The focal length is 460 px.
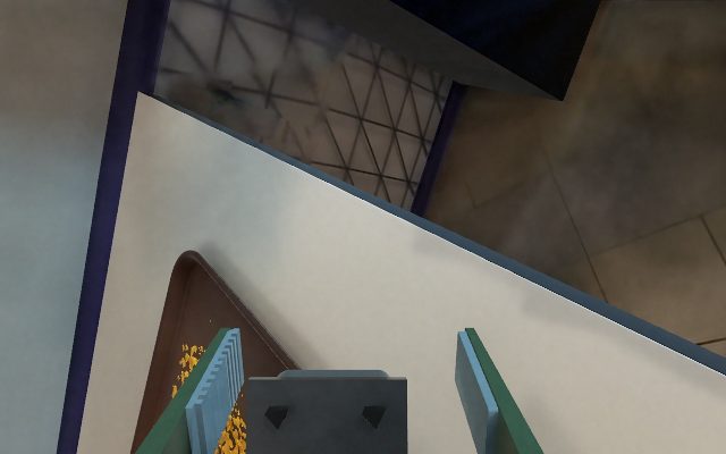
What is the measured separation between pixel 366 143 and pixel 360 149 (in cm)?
2.1

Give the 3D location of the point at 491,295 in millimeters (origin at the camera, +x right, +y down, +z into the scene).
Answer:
(66, 35, 236)

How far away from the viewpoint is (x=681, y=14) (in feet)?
2.680

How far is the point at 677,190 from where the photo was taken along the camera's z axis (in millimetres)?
806

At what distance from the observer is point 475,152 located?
1.109 meters

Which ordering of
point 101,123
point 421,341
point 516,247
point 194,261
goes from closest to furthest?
point 421,341 < point 194,261 < point 101,123 < point 516,247

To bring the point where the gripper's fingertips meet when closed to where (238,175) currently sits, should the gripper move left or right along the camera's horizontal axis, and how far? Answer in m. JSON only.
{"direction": "left", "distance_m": 0.112}

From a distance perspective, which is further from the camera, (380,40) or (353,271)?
(380,40)

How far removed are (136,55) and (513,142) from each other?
2.530 ft

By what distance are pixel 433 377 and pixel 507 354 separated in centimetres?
5.0

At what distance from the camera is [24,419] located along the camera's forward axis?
76.3 centimetres

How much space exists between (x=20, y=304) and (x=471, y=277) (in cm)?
73.8

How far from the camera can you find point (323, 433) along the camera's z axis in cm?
7.6

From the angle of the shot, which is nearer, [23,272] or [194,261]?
[194,261]

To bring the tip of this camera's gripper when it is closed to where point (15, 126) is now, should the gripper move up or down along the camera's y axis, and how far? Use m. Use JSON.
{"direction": "up", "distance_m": 0.185}

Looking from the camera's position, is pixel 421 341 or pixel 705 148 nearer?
pixel 421 341

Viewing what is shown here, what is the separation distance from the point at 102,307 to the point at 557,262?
85.5 centimetres

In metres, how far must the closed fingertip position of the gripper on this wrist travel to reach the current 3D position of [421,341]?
0.096

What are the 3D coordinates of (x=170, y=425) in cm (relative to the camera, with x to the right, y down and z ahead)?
(-5.4, 5.5, 12.7)

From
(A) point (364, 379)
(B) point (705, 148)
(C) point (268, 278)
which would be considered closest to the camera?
(A) point (364, 379)

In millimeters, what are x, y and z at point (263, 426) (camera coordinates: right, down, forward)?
(-17, 33, 76)

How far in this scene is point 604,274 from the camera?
2.908ft

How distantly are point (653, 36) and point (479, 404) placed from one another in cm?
95.4

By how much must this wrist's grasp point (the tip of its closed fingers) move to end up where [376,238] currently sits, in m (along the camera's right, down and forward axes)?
(0.015, -0.043, 0.117)

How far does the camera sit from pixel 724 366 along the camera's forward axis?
176 millimetres

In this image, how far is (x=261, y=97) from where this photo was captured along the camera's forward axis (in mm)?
812

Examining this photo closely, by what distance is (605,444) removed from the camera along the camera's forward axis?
19.3 centimetres
